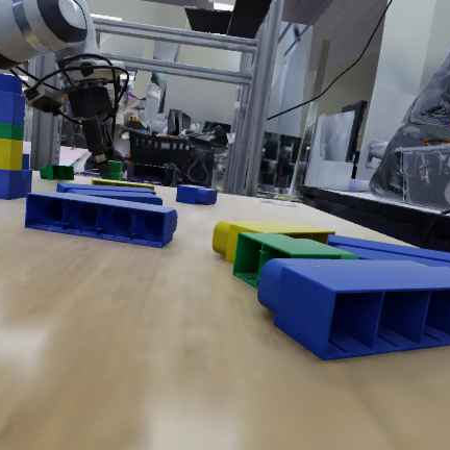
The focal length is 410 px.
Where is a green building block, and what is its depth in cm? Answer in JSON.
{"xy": [51, 174], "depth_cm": 86.6}
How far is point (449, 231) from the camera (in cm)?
67.8
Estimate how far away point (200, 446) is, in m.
0.111
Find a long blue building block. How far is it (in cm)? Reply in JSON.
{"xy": [304, 309], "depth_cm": 18.3}
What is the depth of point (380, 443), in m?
0.122
